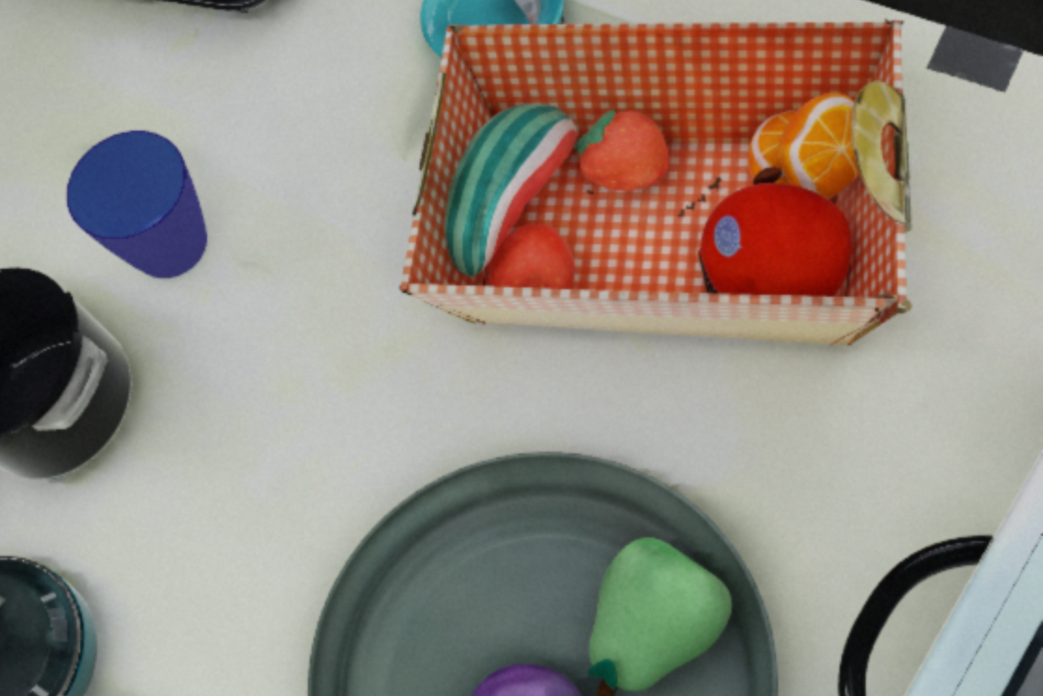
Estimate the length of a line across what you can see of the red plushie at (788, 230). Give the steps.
Real size ≈ 8.1 cm
Edge pixels: (703, 229), (850, 232)
Size in pixels = sqrt((850 - 703)^2 + (232 - 229)^2) = 147 px
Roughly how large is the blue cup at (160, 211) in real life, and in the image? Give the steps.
Real size ≈ 9.6 cm
Edge pixels: (84, 154), (206, 246)
Size in pixels = sqrt((206 - 84)^2 + (246 - 154)^2) = 153 px
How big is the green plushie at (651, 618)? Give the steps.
Real size ≈ 8.7 cm
Edge pixels: (598, 695), (692, 561)
Size in pixels = sqrt((692 - 598)^2 + (695 - 561)^2) = 164 px
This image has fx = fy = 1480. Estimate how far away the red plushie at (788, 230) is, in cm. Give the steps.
Distance from the camera = focal length * real size / size in pixels = 1480 * 8.1 / 147 = 81.6 cm
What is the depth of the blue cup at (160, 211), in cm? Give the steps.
Distance from the camera = focal length * real size / size in pixels = 1480 * 9.6 / 153 = 92.9 cm
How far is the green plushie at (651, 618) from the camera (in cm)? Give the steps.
Distance from the camera = focal length * real size / size in pixels = 1480 * 8.7 / 164 = 78.5 cm
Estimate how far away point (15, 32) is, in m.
1.092
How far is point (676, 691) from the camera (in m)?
0.799
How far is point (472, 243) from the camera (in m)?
0.853
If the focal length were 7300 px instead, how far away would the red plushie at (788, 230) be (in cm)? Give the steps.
Distance from the camera = focal length * real size / size in pixels = 7300 * 8.1 / 147 = 402.2 cm
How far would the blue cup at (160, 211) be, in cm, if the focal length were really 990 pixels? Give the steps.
Distance from the camera = focal length * real size / size in pixels = 990 * 9.6 / 153 = 62.1 cm
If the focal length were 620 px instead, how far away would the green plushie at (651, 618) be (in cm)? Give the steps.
Distance from the camera = focal length * real size / size in pixels = 620 * 8.7 / 164 = 32.9 cm
